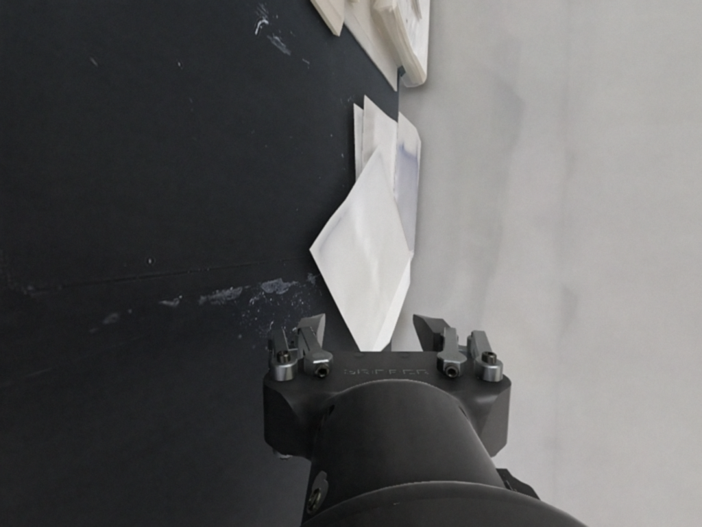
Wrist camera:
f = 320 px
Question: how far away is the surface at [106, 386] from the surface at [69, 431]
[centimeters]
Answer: Approx. 1.8 cm.

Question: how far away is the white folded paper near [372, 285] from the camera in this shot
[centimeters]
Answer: Approx. 33.9 cm.

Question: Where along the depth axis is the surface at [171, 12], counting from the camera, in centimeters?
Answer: Approx. 14.4 cm.

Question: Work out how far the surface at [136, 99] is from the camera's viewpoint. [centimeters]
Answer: Approx. 13.3 cm.

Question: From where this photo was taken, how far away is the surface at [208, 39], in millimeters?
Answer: Approx. 163 mm.

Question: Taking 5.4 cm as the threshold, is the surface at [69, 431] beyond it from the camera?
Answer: Yes.

